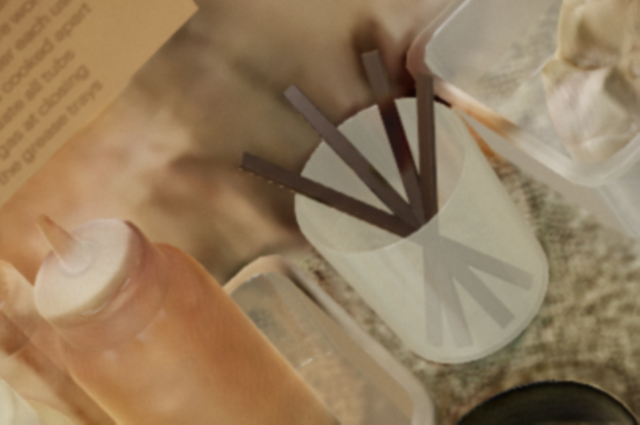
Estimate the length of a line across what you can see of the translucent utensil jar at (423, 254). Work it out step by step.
True size: about 8.0 cm
Endpoints: (361, 297), (509, 196)
Apparent size = sqrt((509 - 361)^2 + (297 - 196)^2) = 179 px
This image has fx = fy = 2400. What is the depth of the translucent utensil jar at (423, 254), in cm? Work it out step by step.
Depth = focal length * true size / apparent size = 2400 * 8.0 / 179 = 107.3 cm
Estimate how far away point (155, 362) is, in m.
0.934
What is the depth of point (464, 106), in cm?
110.6
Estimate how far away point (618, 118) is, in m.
1.096
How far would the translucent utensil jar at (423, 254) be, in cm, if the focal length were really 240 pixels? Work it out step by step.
Depth = focal length * true size / apparent size = 240 * 8.0 / 179 = 10.7 cm
